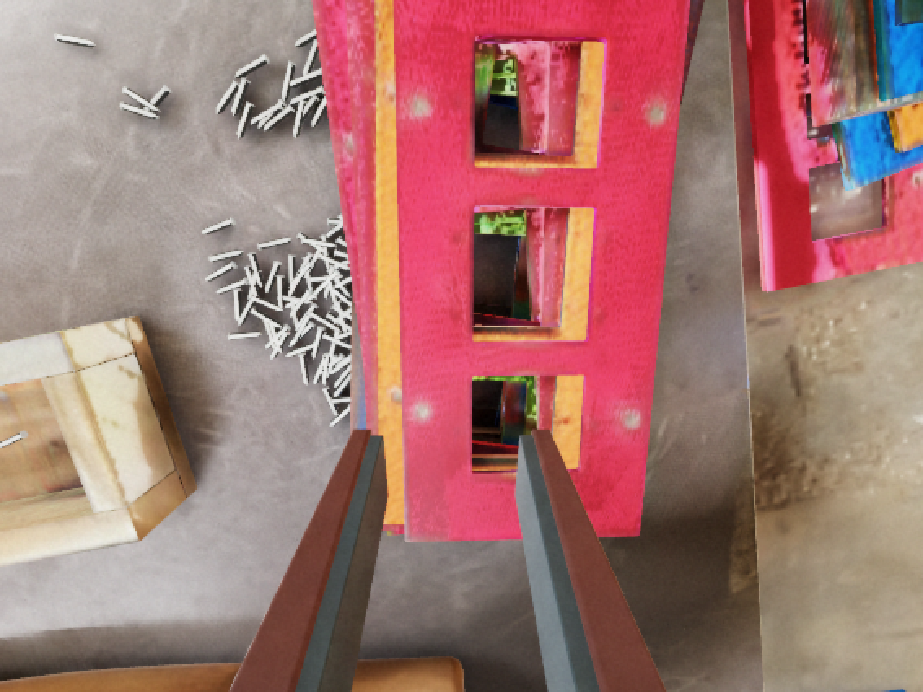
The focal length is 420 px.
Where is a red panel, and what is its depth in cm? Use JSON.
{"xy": [360, 78], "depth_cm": 12.1}
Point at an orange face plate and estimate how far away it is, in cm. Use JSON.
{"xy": [384, 313], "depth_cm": 13.1}
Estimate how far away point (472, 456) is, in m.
0.142
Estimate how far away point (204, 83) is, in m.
0.162
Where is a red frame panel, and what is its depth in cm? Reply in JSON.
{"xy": [612, 0], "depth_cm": 11.5}
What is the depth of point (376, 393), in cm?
13.8
